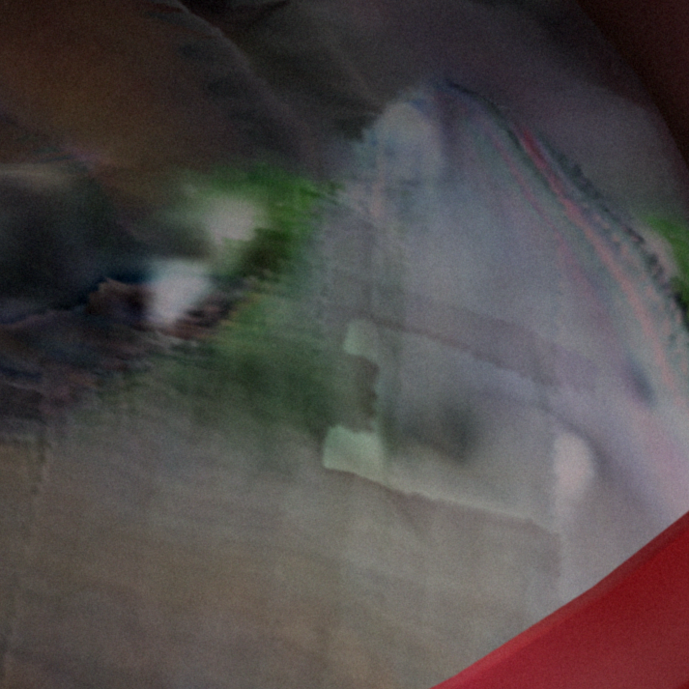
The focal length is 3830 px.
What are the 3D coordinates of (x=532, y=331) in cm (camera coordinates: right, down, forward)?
(3.0, -0.2, 60.4)

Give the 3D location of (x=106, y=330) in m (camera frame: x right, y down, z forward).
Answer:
(-0.036, -0.002, 0.578)

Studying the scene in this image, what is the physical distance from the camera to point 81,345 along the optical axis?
576 mm

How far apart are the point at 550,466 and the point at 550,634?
0.709 ft

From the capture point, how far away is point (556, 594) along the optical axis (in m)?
0.586

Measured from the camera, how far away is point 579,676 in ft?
1.229

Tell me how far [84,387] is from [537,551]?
7.4 cm

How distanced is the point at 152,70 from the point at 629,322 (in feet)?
0.285

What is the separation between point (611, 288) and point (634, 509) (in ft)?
0.133

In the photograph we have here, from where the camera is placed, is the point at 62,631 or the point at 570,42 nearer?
the point at 62,631

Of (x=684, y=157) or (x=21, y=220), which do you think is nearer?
(x=21, y=220)

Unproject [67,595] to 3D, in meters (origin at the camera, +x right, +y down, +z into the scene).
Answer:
(-0.041, 0.037, 0.562)

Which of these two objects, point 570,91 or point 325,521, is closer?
point 325,521

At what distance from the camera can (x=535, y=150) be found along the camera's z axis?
0.630 metres

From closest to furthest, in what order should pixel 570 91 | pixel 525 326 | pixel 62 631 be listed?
pixel 62 631, pixel 525 326, pixel 570 91

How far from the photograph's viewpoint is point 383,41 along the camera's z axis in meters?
0.631

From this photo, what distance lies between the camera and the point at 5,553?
56.3cm

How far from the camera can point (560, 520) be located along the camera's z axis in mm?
590

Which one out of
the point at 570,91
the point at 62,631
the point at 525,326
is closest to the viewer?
the point at 62,631

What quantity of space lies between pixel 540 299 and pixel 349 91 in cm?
4.7

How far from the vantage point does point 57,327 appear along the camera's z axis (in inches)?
22.76

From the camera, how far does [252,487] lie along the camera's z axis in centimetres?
57.7
